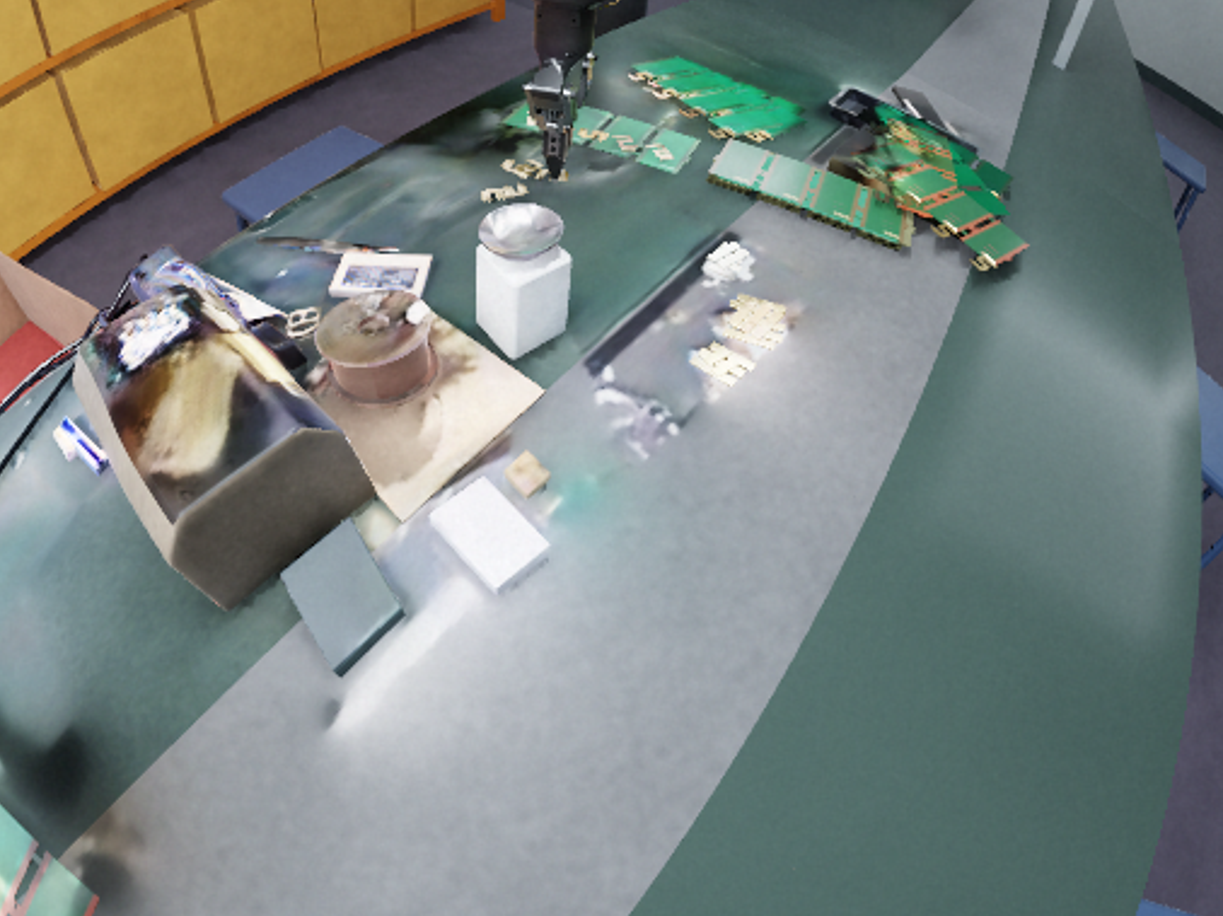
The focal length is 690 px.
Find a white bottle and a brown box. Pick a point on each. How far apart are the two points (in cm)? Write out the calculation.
White bottle: at (508, 303), depth ≈ 42.9 cm
Brown box: at (216, 506), depth ≈ 28.5 cm
Difference in the image plane ≈ 16.3 cm
Depth difference = 42.9 - 28.5 = 14.4 cm
Straight-line distance = sqrt(difference in the image plane^2 + depth difference^2) = sqrt(16.3^2 + 14.4^2) = 21.7 cm
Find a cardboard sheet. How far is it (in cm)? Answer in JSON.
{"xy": [489, 385], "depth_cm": 45.5}
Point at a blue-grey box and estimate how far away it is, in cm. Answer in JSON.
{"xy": [342, 578], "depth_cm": 34.4}
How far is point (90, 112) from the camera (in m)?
1.404
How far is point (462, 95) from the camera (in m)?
2.189
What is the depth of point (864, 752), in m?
0.324
